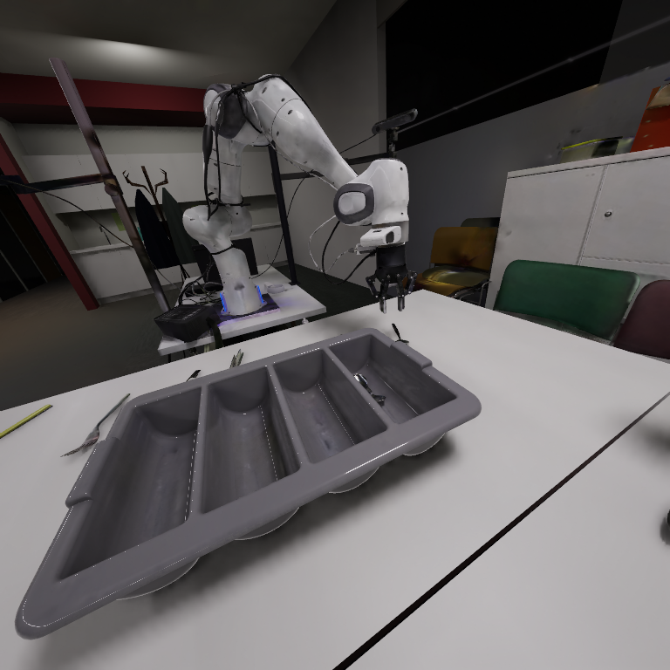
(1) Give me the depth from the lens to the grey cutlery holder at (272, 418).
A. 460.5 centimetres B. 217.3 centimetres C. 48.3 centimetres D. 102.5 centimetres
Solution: C
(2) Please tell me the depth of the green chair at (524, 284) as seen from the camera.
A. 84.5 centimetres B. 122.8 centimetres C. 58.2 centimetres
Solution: B
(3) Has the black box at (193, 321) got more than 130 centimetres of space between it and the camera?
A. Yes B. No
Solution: B
